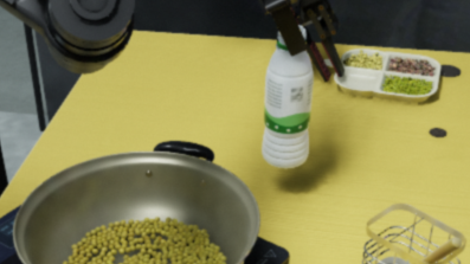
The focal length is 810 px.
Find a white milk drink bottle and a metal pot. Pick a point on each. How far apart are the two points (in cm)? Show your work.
White milk drink bottle: pixel (293, 149), depth ≈ 106.3 cm
Metal pot: pixel (71, 213), depth ≈ 96.9 cm
Difference across the image ≈ 28.8 cm
Depth difference = 106.3 − 96.9 = 9.4 cm
Total distance = √(difference across the image² + depth difference²) = √(28.8² + 9.4²) = 30.3 cm
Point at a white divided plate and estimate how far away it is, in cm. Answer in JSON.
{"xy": [374, 82], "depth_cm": 137.6}
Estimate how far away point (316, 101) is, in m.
1.341
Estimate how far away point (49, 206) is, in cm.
93.7
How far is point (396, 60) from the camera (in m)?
1.419
